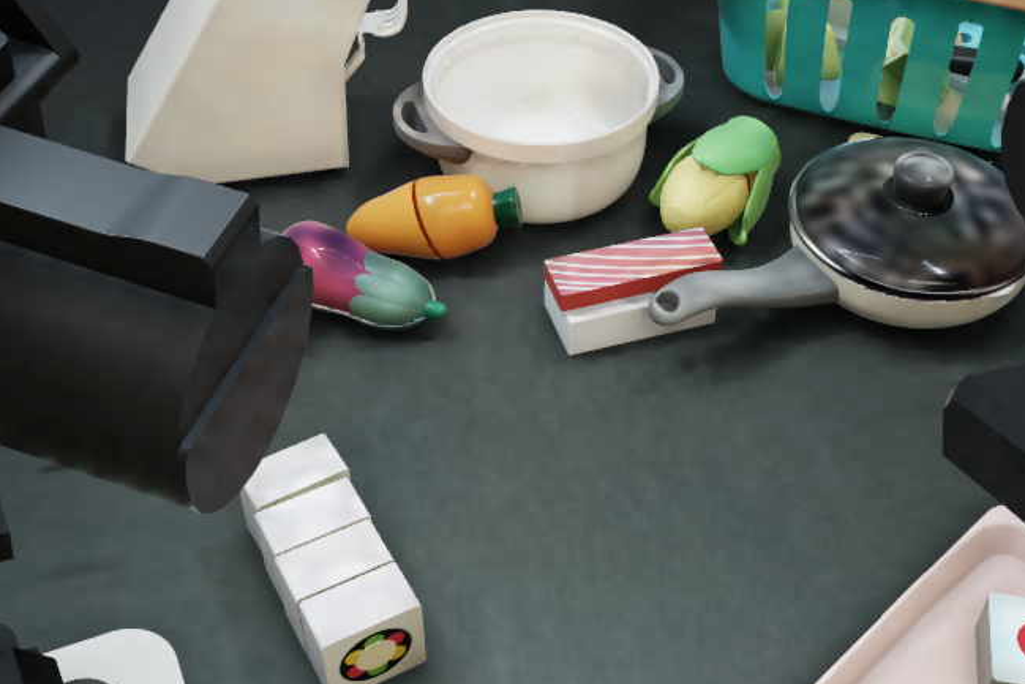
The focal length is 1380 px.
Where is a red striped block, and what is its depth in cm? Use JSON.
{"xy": [586, 281], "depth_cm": 61.3}
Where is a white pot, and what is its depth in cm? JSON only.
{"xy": [570, 108], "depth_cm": 75.3}
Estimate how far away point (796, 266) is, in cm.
63.4
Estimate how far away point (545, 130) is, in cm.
74.3
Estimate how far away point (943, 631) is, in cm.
52.6
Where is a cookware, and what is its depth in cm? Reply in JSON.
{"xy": [899, 204], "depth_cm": 63.5}
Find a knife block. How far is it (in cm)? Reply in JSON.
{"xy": [248, 65], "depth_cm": 65.8}
